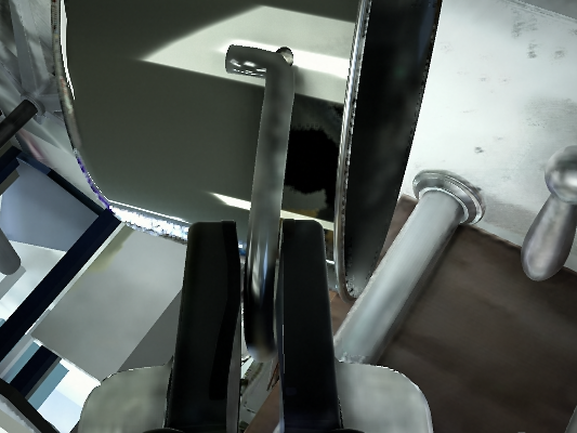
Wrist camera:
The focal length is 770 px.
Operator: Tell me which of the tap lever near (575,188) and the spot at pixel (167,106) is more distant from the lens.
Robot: The tap lever near (575,188)
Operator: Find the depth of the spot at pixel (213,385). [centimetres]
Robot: 9.7cm
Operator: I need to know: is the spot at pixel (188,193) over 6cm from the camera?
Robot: Yes
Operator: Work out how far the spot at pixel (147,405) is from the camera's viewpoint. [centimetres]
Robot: 9.8cm
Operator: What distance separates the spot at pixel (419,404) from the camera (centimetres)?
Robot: 9.9cm
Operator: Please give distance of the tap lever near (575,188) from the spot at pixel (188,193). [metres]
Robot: 0.222m
